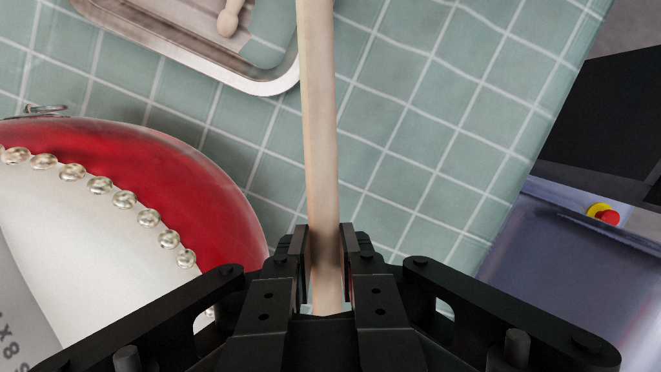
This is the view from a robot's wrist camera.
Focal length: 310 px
(1) What's the depth of point (515, 190) in this frame in cm? Answer in JSON.
Solution: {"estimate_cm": 26.5}
(2) Check which of the drumstick near (226, 24) and point (314, 285) is farther from the camera. Answer in JSON.
Solution: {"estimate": "drumstick near (226, 24)"}
(3) How far apart are point (314, 285) and point (518, 48) in real space, point to point in cm? Answer in JSON.
Solution: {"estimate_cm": 23.3}
(4) How far from the camera would you say point (179, 90) is in cm? Answer in JSON.
Solution: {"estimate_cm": 24.7}
(5) Please report how much more distance separates the camera from point (263, 243) than from point (317, 186). Answer in cm. Answer in JSON.
Solution: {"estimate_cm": 8.7}
